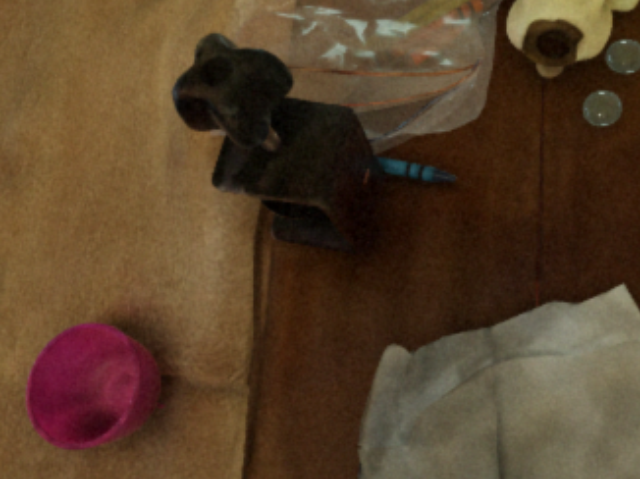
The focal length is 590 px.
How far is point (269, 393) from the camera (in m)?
0.303
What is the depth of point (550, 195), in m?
0.303
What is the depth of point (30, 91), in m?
0.372
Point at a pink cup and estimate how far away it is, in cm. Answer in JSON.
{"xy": [85, 401], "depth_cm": 30.9}
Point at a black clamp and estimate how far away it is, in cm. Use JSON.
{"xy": [222, 85], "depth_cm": 21.1}
